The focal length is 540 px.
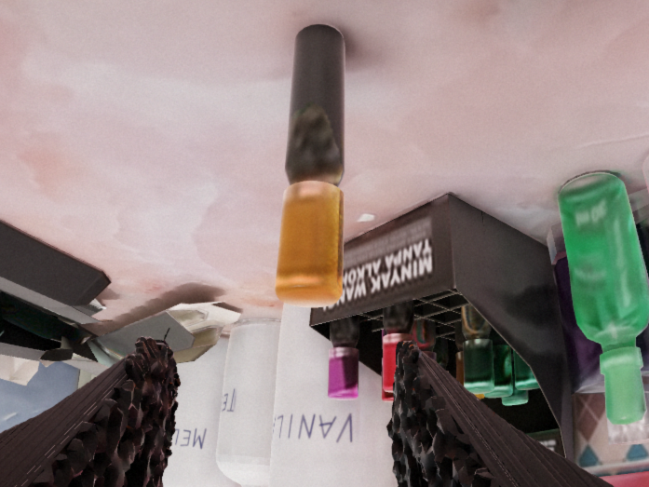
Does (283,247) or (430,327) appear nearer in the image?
(283,247)

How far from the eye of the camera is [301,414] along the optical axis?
32.6 centimetres

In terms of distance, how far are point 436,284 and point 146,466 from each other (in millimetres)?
179

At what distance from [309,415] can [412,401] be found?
25.3 cm

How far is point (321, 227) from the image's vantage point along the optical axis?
0.422ft

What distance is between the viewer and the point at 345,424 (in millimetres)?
316

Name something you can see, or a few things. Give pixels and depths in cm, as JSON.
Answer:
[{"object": "roll-on bottle", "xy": [299, 236], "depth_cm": 12.8}, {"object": "green bottle", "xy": [602, 216], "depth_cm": 21.8}]

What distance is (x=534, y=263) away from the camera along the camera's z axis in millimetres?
286

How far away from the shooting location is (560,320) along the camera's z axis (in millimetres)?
288

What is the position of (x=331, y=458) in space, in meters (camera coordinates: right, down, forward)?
(0.006, 0.131, 0.308)

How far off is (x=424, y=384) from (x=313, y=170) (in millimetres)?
72

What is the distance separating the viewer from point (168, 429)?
9.5 cm

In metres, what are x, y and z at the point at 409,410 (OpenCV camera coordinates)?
(0.014, 0.028, 0.085)

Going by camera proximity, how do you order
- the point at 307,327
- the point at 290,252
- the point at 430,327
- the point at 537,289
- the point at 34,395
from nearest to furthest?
the point at 290,252
the point at 537,289
the point at 430,327
the point at 307,327
the point at 34,395

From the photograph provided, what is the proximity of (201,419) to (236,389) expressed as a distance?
0.063 metres

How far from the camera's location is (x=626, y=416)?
0.190m

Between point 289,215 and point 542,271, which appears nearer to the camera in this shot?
point 289,215

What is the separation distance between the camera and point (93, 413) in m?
0.063
